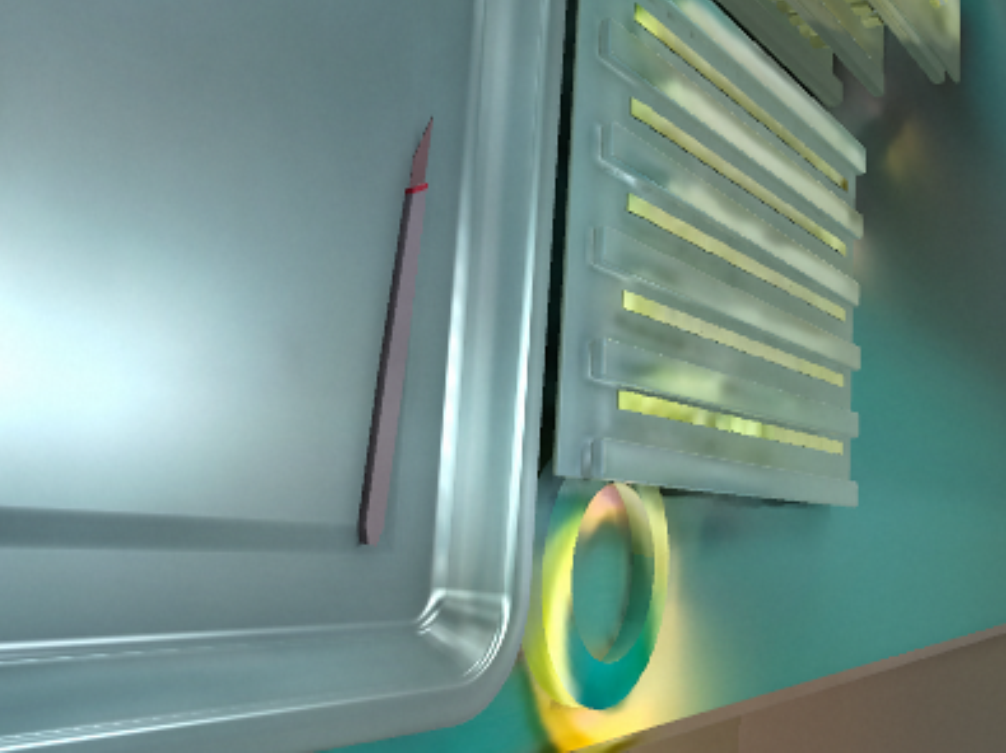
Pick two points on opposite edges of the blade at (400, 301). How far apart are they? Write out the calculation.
Real size ≈ 12.2 cm
Edge pixels: (367, 543), (424, 132)
Apparent size = √((424 - 367)² + (543 - 132)²) = 415 px
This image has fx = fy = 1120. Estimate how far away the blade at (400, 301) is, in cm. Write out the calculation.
Distance from the camera = focal length · real size / apparent size = 1120 · 12.2 / 415 = 32.9 cm
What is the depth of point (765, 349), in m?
0.526
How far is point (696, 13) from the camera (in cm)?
45.6
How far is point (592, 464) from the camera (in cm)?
38.2
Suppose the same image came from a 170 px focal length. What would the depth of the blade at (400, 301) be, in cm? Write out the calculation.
Distance from the camera = focal length · real size / apparent size = 170 · 12.2 / 415 = 5.0 cm
